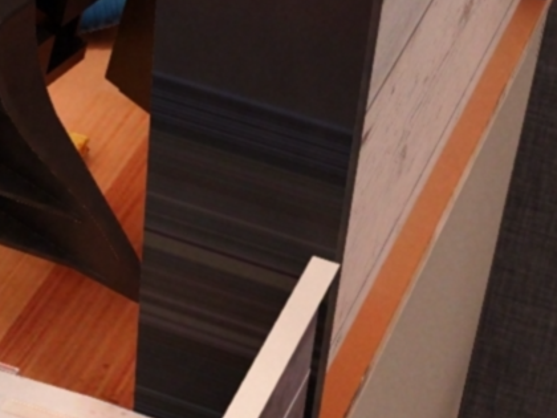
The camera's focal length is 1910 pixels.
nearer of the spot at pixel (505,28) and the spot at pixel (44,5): the spot at pixel (44,5)
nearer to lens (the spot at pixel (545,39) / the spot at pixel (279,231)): the spot at pixel (279,231)
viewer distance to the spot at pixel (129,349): 69.7 centimeters
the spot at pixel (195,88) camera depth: 55.1 centimeters
